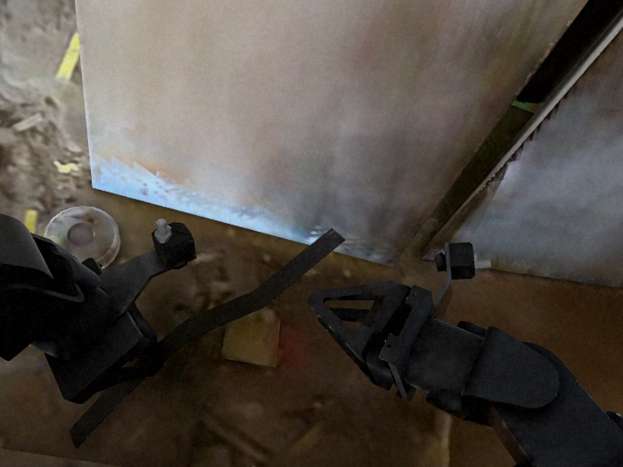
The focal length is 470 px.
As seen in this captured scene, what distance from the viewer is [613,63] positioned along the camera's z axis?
0.404 m

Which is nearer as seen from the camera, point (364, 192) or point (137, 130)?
point (137, 130)

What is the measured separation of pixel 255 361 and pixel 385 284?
0.228 metres

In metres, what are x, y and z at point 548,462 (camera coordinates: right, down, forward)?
(0.147, 0.143, 0.290)

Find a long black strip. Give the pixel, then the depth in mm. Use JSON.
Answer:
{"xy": [245, 306], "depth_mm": 443}

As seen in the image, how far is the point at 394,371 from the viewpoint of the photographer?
346 millimetres

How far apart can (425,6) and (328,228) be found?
29.3 cm

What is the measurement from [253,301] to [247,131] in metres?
0.178

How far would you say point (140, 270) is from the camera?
14.33 inches

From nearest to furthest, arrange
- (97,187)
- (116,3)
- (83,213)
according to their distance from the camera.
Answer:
(116,3) < (83,213) < (97,187)

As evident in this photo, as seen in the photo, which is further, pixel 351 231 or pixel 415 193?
pixel 351 231

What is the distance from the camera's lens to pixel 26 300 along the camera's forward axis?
0.897 ft

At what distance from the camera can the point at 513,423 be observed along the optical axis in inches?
12.09

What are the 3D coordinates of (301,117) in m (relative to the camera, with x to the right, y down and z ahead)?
(-0.010, -0.117, 0.469)

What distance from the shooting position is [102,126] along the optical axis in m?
0.496

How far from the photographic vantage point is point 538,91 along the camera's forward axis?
2.118 feet

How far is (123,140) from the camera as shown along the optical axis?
1.670 feet

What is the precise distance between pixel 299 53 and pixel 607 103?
0.975ft
